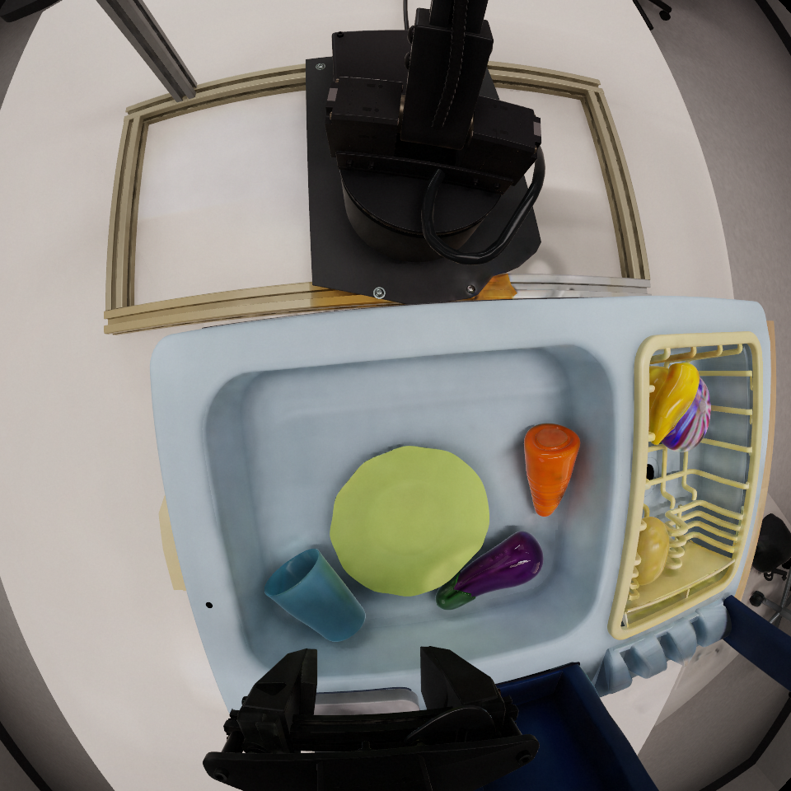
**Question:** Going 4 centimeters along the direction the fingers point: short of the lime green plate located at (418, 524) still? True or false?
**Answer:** true

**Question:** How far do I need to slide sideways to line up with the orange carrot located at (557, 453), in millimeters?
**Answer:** Maybe 92 millimeters to the right.

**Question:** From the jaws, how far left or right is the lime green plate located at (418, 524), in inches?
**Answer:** About 1.1 inches to the right.

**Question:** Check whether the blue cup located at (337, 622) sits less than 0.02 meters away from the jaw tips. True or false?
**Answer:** false

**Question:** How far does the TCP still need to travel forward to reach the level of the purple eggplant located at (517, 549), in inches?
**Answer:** 1.7 inches from the fingertips.

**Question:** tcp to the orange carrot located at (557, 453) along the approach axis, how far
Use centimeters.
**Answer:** Roughly 2.6 centimeters ahead of the tips.

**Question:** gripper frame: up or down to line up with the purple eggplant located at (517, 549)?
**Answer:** The gripper should go up.

